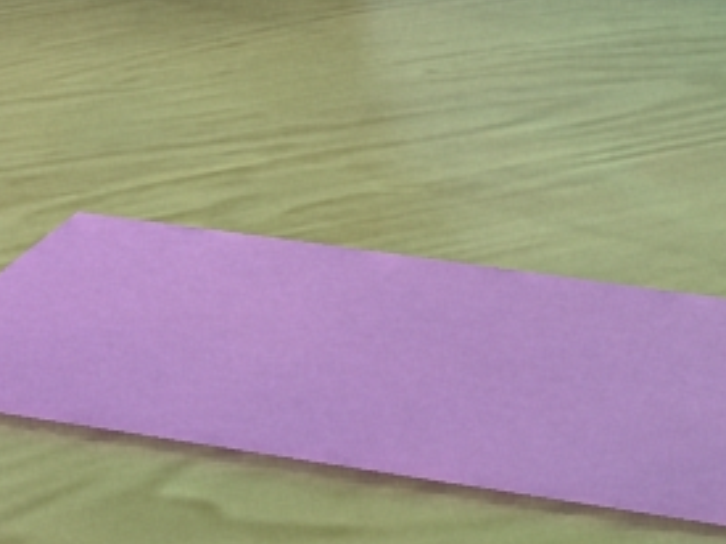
From the lens, pixel (77, 1) is about 897 millimetres away.
Pixel (283, 202) is at a depth of 745 millimetres.
In this image, the depth of pixel (508, 371) is roughly 645 millimetres.
The difference in camera distance, pixel (220, 141) minus pixel (389, 334), is 122 millimetres.
From where the picture was taken, pixel (460, 207) is about 742 millimetres away.
